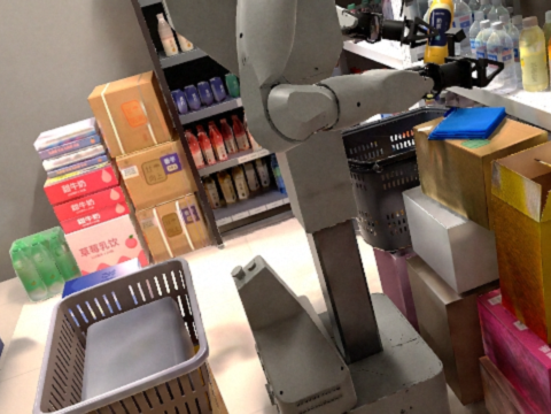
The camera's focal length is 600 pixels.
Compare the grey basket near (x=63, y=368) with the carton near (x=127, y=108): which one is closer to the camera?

The grey basket, I think.

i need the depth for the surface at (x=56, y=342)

Somewhere near 1.27 metres.

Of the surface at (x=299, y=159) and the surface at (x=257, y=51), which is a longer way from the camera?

It's the surface at (x=299, y=159).

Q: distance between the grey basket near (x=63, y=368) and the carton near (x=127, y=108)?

The distance is about 2.09 metres.

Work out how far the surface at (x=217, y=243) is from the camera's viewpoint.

I'd estimate 3.38 metres.

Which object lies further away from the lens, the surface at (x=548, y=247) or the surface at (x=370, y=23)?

The farther one is the surface at (x=370, y=23).

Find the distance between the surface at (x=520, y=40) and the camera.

Maybe 1.63 metres.

